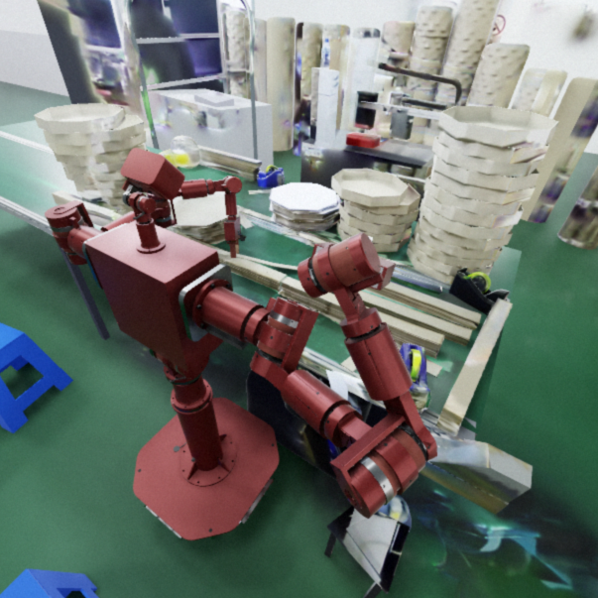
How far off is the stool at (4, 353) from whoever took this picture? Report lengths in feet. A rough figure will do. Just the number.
6
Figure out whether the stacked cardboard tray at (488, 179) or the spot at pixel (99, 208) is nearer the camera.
stacked cardboard tray at (488, 179)
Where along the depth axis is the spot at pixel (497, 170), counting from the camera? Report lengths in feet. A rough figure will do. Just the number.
4
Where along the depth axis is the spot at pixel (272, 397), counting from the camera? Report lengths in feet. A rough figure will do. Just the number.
5
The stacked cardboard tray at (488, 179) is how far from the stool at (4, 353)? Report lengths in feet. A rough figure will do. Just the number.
8
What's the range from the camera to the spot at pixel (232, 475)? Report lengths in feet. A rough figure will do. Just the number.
5
